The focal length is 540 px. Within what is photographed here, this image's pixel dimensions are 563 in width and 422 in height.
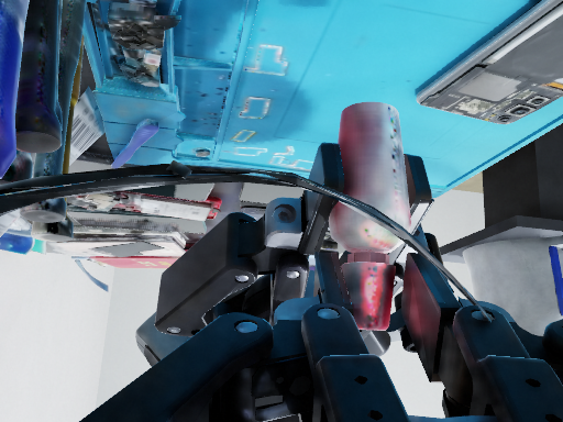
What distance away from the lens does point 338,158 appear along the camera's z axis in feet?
0.572

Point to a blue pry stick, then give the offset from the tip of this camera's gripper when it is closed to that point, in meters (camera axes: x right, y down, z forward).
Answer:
[141,139], offset (-0.126, -0.073, 0.215)

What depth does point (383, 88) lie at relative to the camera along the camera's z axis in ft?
1.087

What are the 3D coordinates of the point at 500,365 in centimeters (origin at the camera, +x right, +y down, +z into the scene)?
(4.0, 2.8, 9.9)

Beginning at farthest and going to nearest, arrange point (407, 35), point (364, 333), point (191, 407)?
point (407, 35)
point (364, 333)
point (191, 407)

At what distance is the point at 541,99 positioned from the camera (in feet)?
1.038

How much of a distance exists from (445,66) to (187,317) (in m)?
0.199

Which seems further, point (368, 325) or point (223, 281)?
point (223, 281)

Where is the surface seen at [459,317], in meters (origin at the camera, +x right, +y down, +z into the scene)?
(0.040, 0.024, 0.123)

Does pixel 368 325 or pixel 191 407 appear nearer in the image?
pixel 191 407

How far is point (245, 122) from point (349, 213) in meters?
0.236

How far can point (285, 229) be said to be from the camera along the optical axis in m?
0.187

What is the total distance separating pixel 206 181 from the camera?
10.9cm

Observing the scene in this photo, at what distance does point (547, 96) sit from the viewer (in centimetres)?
31.4

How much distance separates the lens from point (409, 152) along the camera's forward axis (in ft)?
1.395

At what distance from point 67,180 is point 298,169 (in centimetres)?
38.6

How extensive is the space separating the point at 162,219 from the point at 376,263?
51.0 cm

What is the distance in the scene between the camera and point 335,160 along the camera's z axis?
0.174 metres
